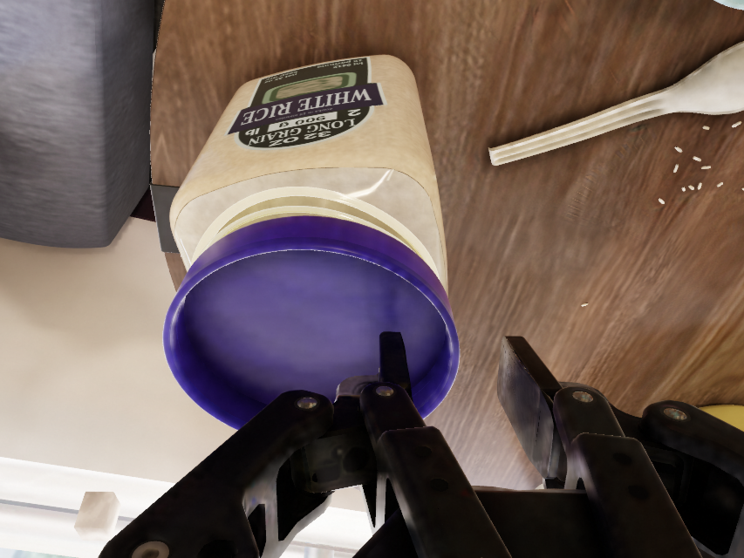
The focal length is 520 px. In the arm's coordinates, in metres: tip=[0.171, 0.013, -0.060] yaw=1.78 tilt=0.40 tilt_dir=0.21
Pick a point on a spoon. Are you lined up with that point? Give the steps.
Spoon: pixel (735, 77)
Where the gripper would land: (446, 353)
Gap right in the image ≈ 0.153 m
Gap up in the image ≈ 0.047 m
Image right, in the arm's axes = (cos(yaw), sin(yaw)) = (cos(1.78), sin(1.78)) = (-0.208, 0.978)
Image up, in the arm's axes = (-sin(yaw), cos(yaw)) = (-0.978, -0.208)
Move = gap right * image right + gap up * image up = 0.153 * (-0.208, 0.978) + 0.047 * (-0.978, -0.208) = (-0.078, 0.140) m
New position = tip + move = (0.171, 0.013) + (-0.078, 0.140) = (0.093, 0.153) m
Distance to move = sqrt((-0.078)^2 + 0.140^2) = 0.160 m
Lined up (within 0.02 m)? 0.160 >= 0.02, so no
